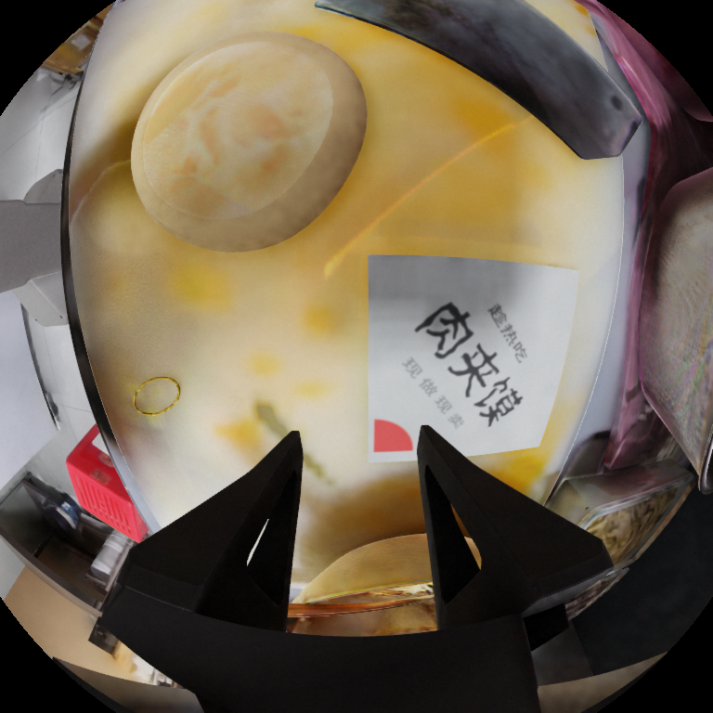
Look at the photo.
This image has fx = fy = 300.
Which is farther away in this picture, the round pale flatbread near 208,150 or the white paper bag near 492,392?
the white paper bag

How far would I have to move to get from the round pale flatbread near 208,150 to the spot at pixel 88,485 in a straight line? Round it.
106 centimetres

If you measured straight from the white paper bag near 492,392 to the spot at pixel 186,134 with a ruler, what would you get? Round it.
20 centimetres

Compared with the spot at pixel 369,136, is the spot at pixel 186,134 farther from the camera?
no

